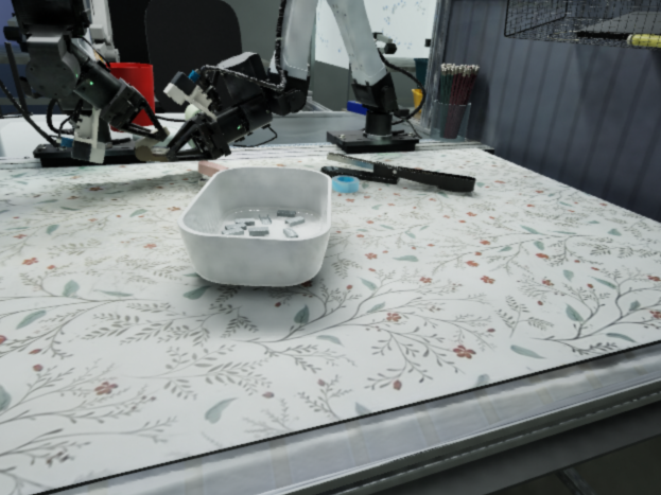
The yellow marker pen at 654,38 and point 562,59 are 13.2 inches apart.
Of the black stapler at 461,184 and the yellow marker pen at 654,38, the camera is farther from the black stapler.
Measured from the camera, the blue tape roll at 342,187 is 30.2 inches away.
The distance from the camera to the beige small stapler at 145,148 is 29.9 inches.
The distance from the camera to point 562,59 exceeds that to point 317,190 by 10.2 inches.
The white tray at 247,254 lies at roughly 17.6 inches from the camera.
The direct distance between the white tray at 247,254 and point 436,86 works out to 41.4 inches.
